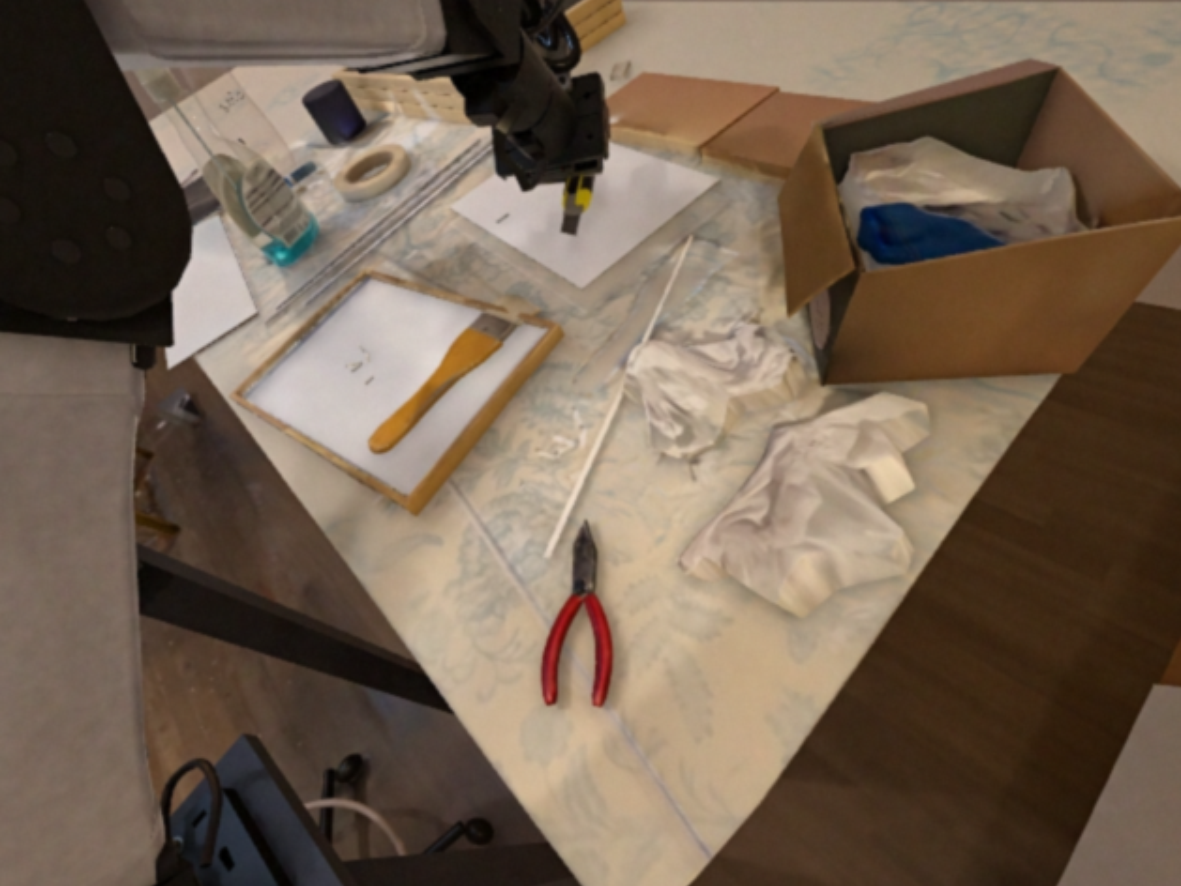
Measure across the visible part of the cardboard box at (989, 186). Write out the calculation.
Physical size: about 21.2 cm
Edge pixels: (981, 73), (1005, 375)
Size in the image = sqrt((1005 - 981)^2 + (375 - 73)^2) = 303 px
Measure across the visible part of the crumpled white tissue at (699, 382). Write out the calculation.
Physical size: about 11.9 cm
Edge pixels: (646, 412), (780, 338)
Size in the image = sqrt((780 - 646)^2 + (412 - 338)^2) = 153 px
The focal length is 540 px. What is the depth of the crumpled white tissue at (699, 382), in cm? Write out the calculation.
Depth = focal length * physical size / size in the image = 540 * 11.9 / 153 = 42.0 cm
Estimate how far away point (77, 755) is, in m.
0.176
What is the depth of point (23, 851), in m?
0.164
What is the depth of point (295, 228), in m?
0.726
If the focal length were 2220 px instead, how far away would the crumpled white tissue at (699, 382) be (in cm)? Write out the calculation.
Depth = focal length * physical size / size in the image = 2220 * 11.9 / 153 = 172.7 cm
